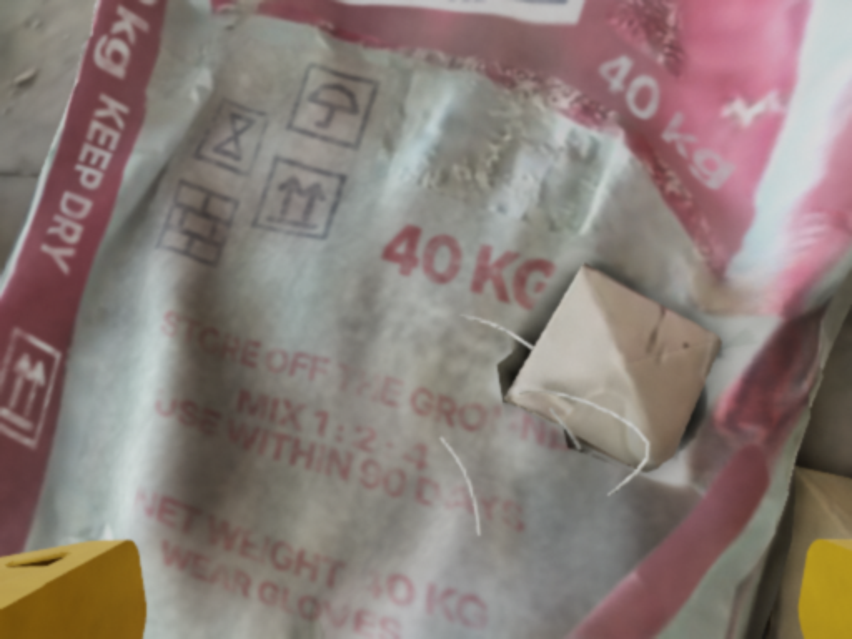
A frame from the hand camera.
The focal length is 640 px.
Input: State the gripper-frame displacement from the fingertips to the point at (x=503, y=614). Answer in centimetres. Digits only. Use signs: + is right and up and forward.
Output: +2.0, -10.0, +10.5
Input: Check: the point at (x=325, y=405) lies to the left of the end effector?
Output: Yep.
Input: you're the gripper. is the point at (x=425, y=421) less than 30 centimetres from your fingertips?
Output: Yep.
Input: Looking down the gripper's axis, how far ahead of the tips is the point at (x=325, y=405) (centimetres)? Digits only.
Output: 18.6
